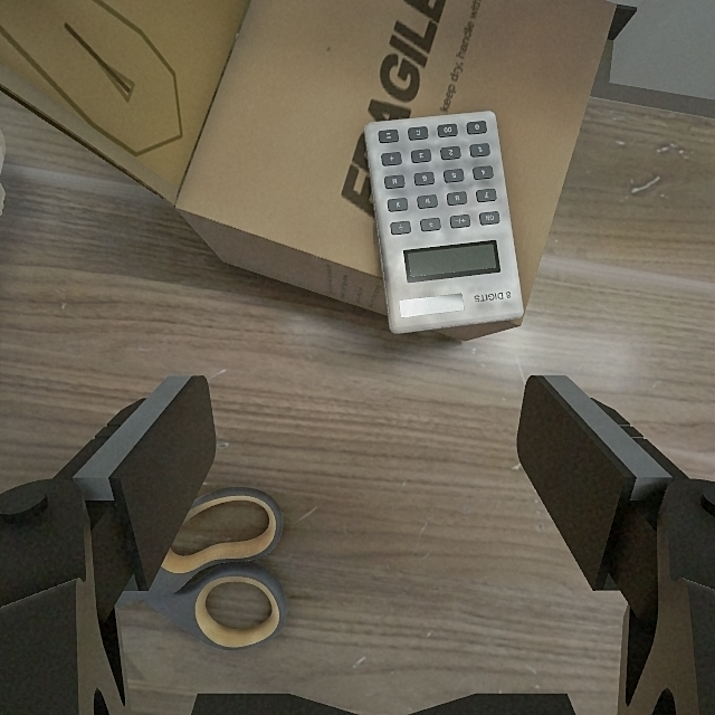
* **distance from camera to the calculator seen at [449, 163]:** 18 cm
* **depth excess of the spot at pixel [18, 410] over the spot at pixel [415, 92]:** 7 cm
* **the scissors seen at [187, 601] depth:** 24 cm
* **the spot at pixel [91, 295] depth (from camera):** 26 cm
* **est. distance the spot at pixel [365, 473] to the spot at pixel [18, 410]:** 20 cm
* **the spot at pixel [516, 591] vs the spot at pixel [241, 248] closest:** the spot at pixel [241, 248]
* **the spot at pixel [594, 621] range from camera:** 26 cm
